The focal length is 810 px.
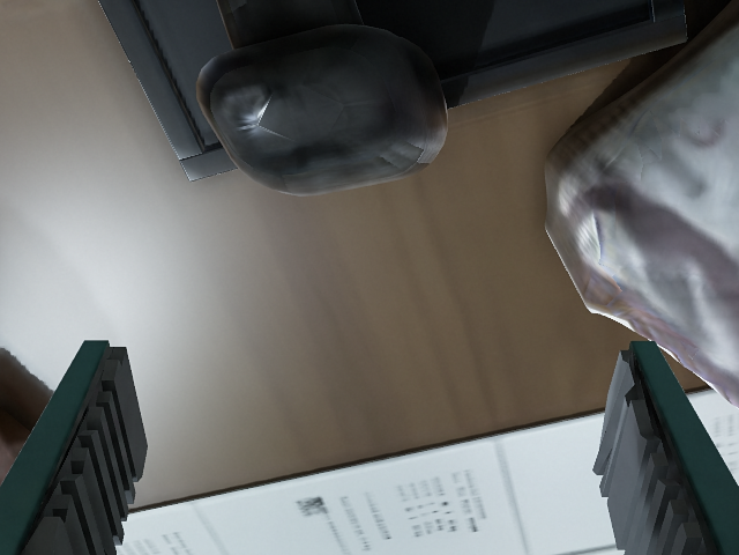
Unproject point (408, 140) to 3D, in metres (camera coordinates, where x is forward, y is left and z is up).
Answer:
(0.202, -0.010, 0.034)

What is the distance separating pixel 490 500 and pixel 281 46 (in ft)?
0.926

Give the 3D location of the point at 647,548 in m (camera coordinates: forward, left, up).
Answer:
(0.115, -0.040, -0.039)

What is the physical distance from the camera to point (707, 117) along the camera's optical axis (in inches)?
9.41

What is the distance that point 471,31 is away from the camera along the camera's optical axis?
25.5 centimetres

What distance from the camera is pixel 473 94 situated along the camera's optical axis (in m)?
0.264

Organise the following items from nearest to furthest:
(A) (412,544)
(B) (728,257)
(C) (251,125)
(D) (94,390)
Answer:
(D) (94,390) → (C) (251,125) → (B) (728,257) → (A) (412,544)

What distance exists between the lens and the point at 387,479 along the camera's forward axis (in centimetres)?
38.8

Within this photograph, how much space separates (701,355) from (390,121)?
128mm

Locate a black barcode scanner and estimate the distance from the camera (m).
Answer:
[268,93], 0.180 m

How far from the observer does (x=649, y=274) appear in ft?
0.804

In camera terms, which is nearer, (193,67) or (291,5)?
(291,5)

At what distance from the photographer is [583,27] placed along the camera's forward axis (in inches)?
10.01

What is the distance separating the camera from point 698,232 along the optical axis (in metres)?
0.239

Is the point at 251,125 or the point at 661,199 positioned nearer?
the point at 251,125

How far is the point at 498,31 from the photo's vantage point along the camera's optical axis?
0.255m

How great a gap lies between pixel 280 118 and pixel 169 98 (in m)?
0.094

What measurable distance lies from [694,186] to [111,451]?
18.5cm
